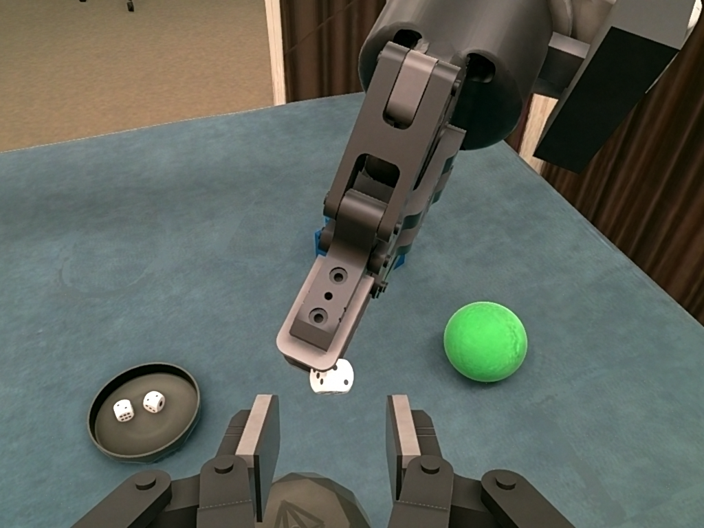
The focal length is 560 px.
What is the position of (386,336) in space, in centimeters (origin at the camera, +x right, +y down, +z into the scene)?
(3.1, 6.4, 49.3)

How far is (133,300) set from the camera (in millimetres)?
524

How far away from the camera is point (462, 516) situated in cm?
13.9

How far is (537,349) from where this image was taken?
48.3 centimetres

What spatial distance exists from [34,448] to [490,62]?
0.412 meters

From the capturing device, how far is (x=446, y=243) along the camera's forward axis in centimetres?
58.4

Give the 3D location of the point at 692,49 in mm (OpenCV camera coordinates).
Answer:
(444, -279, 726)

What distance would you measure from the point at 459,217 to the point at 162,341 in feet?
1.097

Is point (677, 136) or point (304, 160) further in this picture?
point (677, 136)

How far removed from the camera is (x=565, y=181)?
1.048 metres

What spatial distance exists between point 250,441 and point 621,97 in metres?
0.194

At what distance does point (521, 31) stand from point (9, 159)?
0.692 m

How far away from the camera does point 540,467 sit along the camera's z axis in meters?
0.405

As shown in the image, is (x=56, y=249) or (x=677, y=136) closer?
(x=56, y=249)

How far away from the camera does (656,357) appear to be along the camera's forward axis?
0.478 m

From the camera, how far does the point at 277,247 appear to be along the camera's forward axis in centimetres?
58.0

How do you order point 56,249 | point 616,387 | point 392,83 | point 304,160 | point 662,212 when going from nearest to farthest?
1. point 392,83
2. point 616,387
3. point 56,249
4. point 304,160
5. point 662,212
